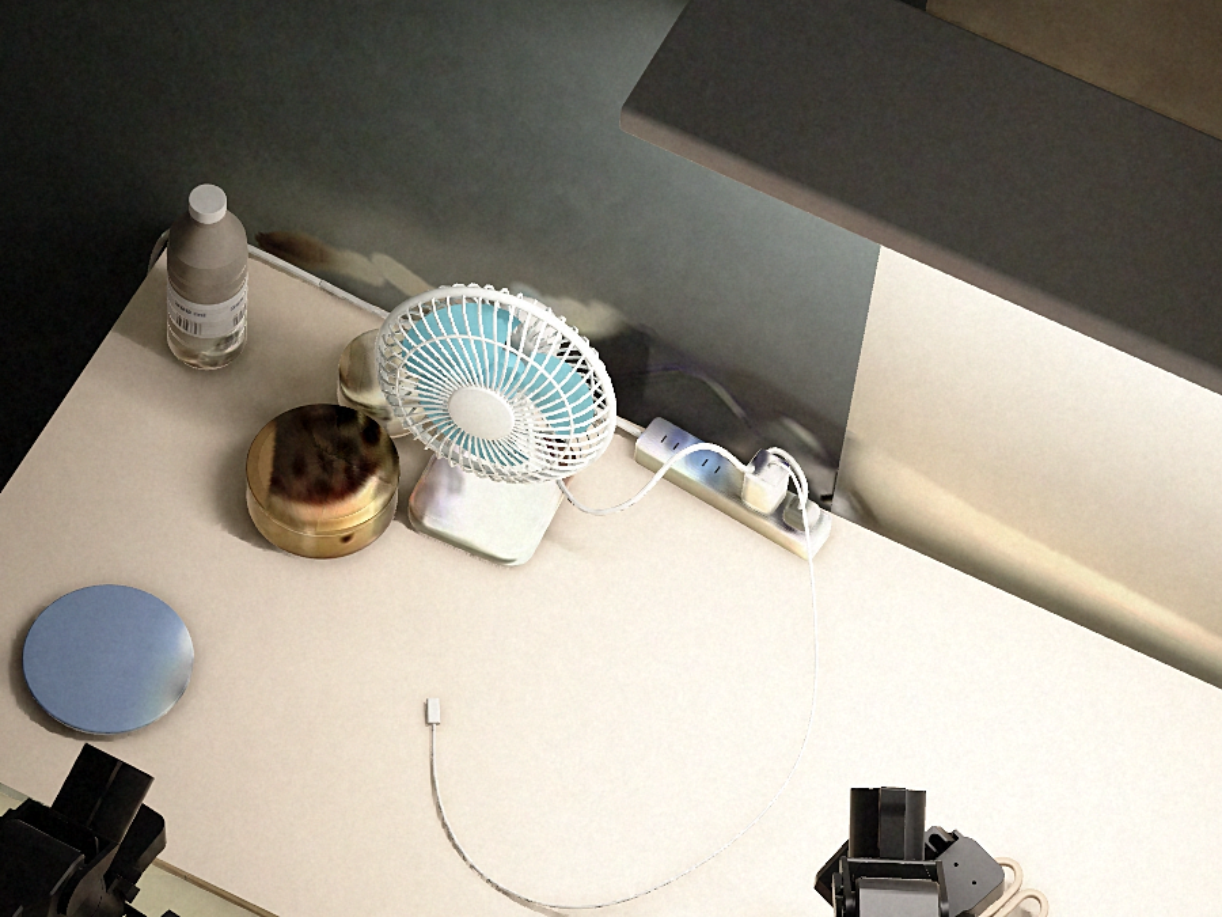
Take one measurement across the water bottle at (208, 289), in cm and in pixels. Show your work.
True size: about 6.4 cm
Opposite edges: (167, 289), (246, 289)
Size in pixels = 246 - 167 = 79 px
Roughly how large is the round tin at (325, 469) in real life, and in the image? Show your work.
True size: about 12.4 cm
Opposite edges: (246, 469), (400, 469)
Size in pixels = 400 - 246 = 154 px
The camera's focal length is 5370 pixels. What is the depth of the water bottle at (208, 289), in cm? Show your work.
Distance = focal length * true size / size in pixels = 5370 * 6.4 / 79 = 435.0 cm
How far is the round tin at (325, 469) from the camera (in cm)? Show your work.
Distance = focal length * true size / size in pixels = 5370 * 12.4 / 154 = 432.4 cm
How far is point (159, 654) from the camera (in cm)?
427.0
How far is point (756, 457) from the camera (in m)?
4.343
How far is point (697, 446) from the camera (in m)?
4.285
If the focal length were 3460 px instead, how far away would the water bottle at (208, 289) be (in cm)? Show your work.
Distance = focal length * true size / size in pixels = 3460 * 6.4 / 79 = 280.3 cm
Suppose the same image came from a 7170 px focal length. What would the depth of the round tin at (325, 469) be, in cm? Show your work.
Distance = focal length * true size / size in pixels = 7170 * 12.4 / 154 = 577.3 cm
